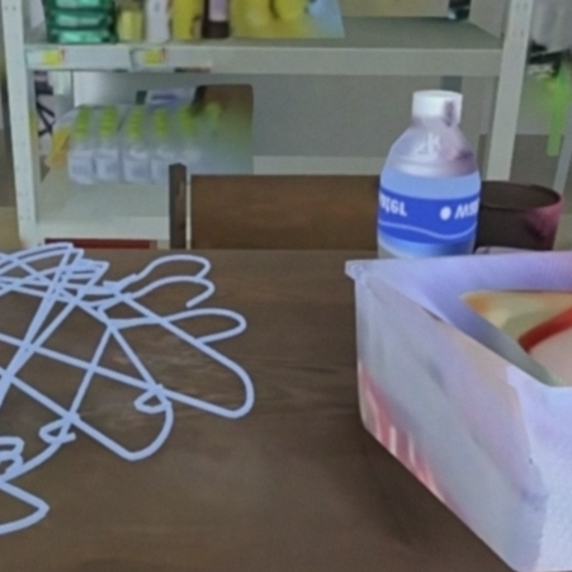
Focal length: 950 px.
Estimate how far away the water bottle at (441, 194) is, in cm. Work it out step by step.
Real size ≈ 6.7 cm
Endpoints: (379, 191), (479, 197)
Size in the image = sqrt((479 - 379)^2 + (197 - 191)^2) = 100 px
Depth = focal length * real size / size in the image = 950 * 6.7 / 100 = 63.6 cm
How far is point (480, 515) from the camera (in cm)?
54.4
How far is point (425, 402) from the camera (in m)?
0.577
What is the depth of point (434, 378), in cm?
56.2
